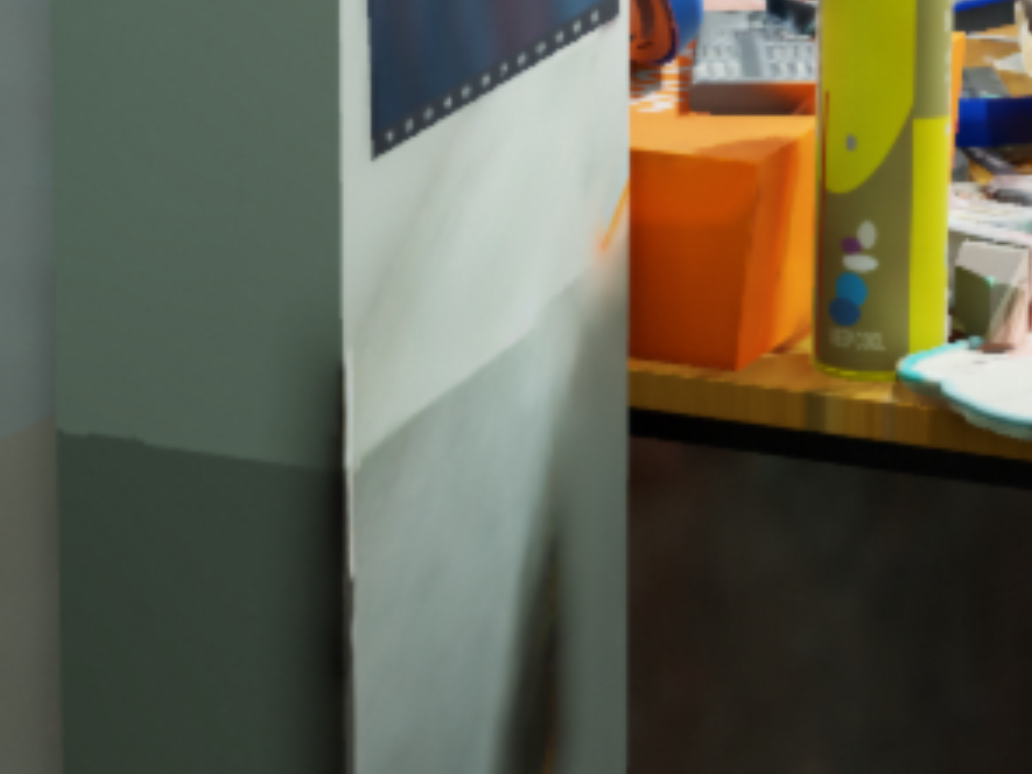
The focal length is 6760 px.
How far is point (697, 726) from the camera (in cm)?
369.2
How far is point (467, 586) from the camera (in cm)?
308.3
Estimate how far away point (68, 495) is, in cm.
301.4
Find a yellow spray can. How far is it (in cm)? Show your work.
Location: (890, 201)
Edge pixels: (815, 118), (951, 120)
Span in the image = √((951 − 815)² + (120 − 118)²) = 136 px
Physical span ≈ 6.4 cm
Depth = focal length × physical span ÷ span in the image = 6760 × 6.4 ÷ 136 = 318.1 cm
